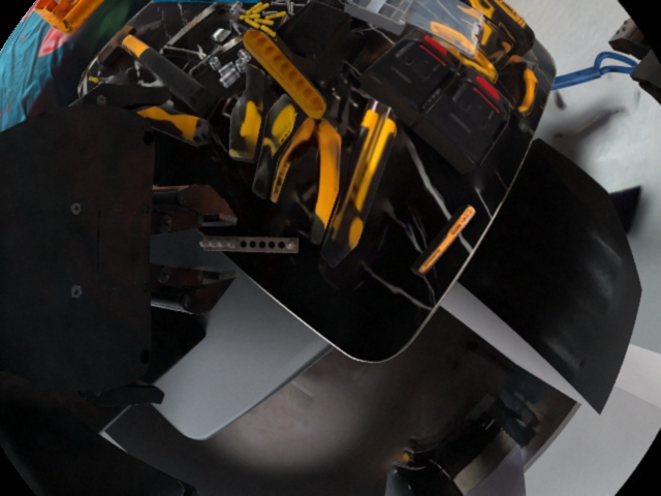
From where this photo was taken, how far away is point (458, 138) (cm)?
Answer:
19.1 centimetres
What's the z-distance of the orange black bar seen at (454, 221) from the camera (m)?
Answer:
0.211 metres
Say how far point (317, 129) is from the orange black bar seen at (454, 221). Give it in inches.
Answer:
5.5 inches
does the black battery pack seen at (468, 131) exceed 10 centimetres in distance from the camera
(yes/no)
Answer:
Yes
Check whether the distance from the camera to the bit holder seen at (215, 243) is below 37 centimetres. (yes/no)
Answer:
Yes
